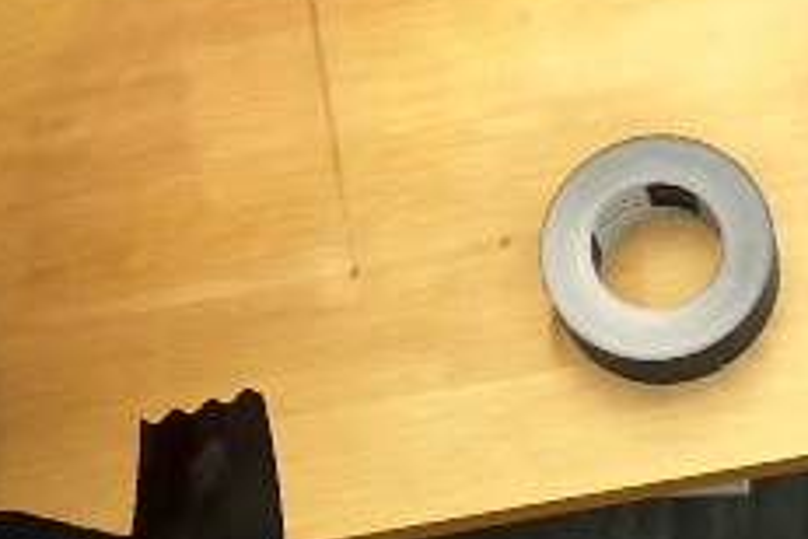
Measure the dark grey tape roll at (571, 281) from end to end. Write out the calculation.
True size ≈ 13.3 cm
Edge pixels: (606, 147), (718, 370)
Size in pixels = sqrt((718 - 606)^2 + (370 - 147)^2) = 250 px
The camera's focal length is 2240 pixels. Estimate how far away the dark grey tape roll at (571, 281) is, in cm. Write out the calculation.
Distance from the camera = focal length * true size / size in pixels = 2240 * 13.3 / 250 = 119.2 cm
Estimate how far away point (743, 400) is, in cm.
120.8
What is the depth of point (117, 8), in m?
1.29
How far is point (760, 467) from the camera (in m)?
1.21
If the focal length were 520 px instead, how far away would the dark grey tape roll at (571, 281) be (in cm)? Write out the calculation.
Distance from the camera = focal length * true size / size in pixels = 520 * 13.3 / 250 = 27.7 cm
